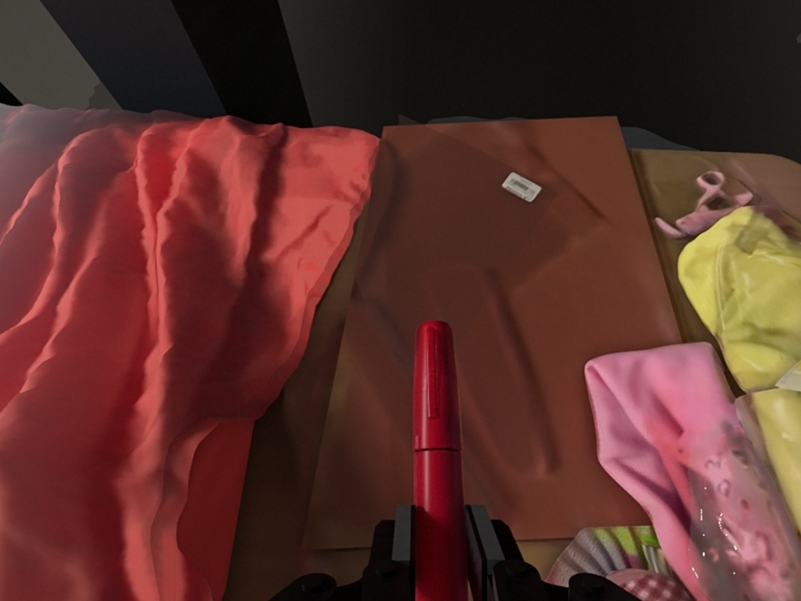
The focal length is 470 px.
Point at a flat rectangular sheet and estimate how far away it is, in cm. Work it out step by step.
Position in the image: (441, 183)
Edges: (365, 202), (497, 288)
Size in the image = sqrt((497 - 365)^2 + (288 - 202)^2) = 158 px
Real size: about 11.4 cm
Distance from the camera = focal length * real size / size in the image = 470 * 11.4 / 158 = 33.9 cm
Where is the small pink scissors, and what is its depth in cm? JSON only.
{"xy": [728, 185], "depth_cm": 34.1}
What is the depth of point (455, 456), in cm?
17.1
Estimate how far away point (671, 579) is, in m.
0.227
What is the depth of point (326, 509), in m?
0.260
